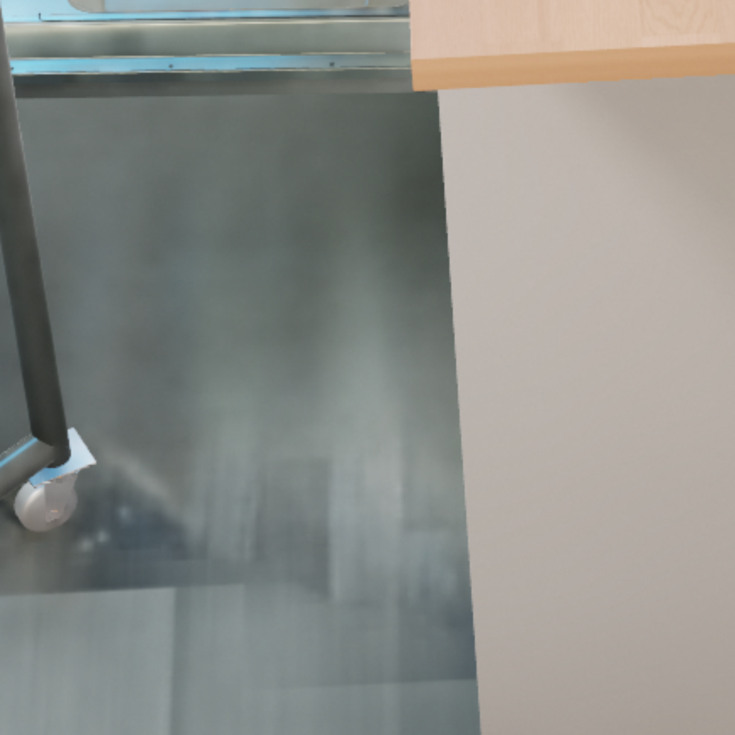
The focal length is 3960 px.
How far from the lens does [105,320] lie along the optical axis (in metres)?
3.774

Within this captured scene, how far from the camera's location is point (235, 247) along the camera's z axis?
3837 mm

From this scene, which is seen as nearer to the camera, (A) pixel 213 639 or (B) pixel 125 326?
(A) pixel 213 639

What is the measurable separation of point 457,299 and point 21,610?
0.695 metres

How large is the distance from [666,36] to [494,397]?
0.531m

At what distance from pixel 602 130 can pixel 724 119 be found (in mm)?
89

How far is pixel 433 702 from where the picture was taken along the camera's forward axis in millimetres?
3399

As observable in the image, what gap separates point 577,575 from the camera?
3196 millimetres

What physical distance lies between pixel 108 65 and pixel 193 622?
1.779ft

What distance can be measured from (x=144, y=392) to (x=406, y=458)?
0.869 feet

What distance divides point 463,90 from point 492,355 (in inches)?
10.44

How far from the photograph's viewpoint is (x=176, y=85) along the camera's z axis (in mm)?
3671

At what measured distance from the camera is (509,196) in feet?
9.559

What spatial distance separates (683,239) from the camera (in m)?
2.944

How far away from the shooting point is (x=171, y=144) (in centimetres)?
395.5

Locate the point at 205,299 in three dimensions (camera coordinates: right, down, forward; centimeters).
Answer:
(-15.5, -6.5, 378.6)

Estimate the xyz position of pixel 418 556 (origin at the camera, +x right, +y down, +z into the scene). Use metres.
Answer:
(0.045, 0.168, 3.524)

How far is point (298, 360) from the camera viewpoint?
146.31 inches

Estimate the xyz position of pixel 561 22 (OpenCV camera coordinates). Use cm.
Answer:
(12.8, -22.8, 261.1)

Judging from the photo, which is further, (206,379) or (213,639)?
(206,379)
